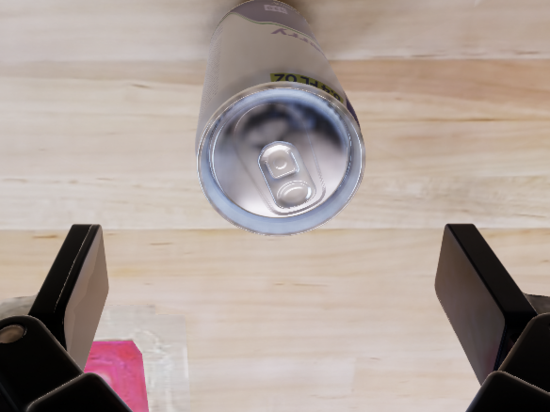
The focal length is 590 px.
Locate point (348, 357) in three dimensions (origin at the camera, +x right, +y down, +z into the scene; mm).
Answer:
(48, 100, 398)

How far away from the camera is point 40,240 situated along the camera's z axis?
0.34 m

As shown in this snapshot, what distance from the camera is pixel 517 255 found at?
0.36 meters

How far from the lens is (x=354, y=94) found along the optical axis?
0.31m

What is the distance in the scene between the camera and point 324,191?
185 millimetres

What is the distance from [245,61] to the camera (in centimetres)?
18.6

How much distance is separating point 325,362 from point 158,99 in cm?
20.9

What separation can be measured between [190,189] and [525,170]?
0.19 m

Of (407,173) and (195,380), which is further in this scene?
(195,380)

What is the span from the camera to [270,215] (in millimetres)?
188

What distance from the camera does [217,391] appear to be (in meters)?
0.41

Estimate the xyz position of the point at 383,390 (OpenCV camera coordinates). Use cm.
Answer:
(7.3, 12.6, 41.4)

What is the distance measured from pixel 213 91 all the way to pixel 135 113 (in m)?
0.13

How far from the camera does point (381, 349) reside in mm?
396

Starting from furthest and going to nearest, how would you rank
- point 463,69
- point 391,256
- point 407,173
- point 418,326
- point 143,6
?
point 418,326
point 391,256
point 407,173
point 463,69
point 143,6

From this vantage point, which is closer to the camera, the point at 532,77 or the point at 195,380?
the point at 532,77

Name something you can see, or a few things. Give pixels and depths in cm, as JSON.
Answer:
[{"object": "can", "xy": [299, 181], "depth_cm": 18.0}]

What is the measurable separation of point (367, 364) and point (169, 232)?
16.3 centimetres
